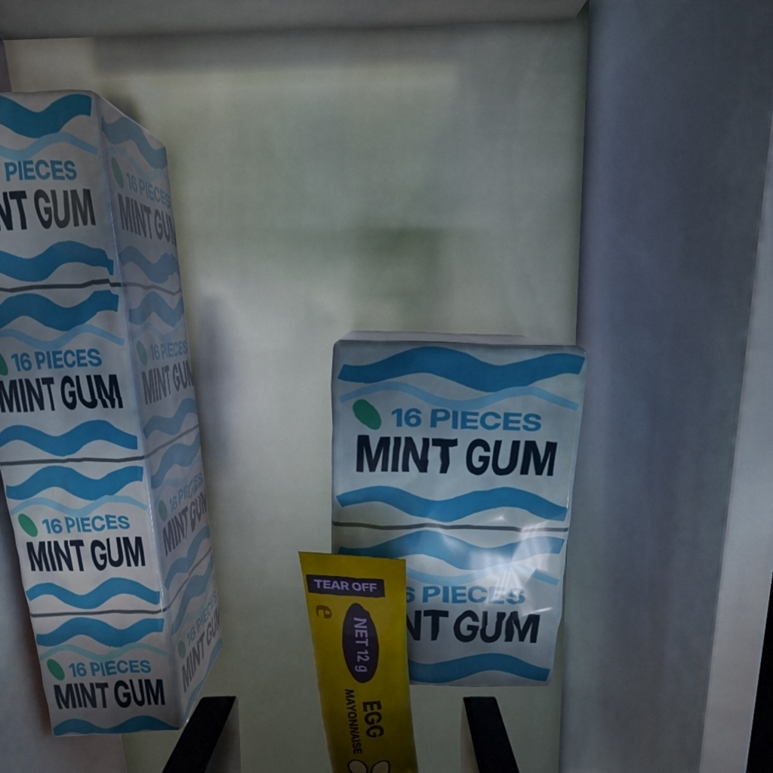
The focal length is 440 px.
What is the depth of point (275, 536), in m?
0.196
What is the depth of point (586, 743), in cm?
18.6
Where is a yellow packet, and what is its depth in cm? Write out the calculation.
Location: (371, 603)
Edges: (314, 664), (407, 659)
Size in pixels = √((407 − 314)² + (664 − 659)²) = 93 px
True size ≈ 2.8 cm
Depth = focal length × true size / size in pixels = 440 × 2.8 / 93 = 13.2 cm
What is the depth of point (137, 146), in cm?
14.6
